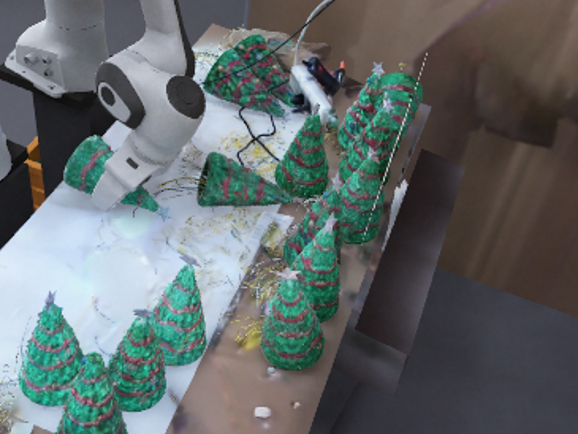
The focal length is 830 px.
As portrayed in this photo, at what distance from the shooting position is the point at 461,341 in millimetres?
2334

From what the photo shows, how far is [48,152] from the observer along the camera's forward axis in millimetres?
1835

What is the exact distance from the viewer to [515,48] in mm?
1993

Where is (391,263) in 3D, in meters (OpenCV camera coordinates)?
(0.164, 0.075, 1.325)

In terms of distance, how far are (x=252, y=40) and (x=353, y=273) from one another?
0.606m

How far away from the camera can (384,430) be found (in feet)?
6.875

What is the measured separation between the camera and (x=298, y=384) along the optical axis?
1264 millimetres

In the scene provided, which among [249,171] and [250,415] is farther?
[249,171]

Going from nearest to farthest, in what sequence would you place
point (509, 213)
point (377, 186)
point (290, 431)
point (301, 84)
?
point (290, 431) → point (377, 186) → point (301, 84) → point (509, 213)

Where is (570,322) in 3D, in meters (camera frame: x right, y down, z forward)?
(0.828, 0.309, 2.435)

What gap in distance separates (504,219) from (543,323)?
35.1 centimetres

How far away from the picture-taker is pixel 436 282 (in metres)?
2.484

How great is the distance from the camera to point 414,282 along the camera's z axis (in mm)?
1301

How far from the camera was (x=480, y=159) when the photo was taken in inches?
87.59

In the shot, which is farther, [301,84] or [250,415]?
[301,84]

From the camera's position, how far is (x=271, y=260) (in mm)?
1453

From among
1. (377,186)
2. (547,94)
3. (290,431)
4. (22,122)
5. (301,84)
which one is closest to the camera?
(290,431)

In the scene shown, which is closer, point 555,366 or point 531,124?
point 531,124

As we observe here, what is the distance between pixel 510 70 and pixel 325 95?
1.877 feet

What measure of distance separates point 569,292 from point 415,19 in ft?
3.051

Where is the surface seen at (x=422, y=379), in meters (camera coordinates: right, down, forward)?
(0.358, 0.436, 2.223)

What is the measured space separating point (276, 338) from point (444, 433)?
1028mm

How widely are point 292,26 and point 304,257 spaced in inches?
41.18
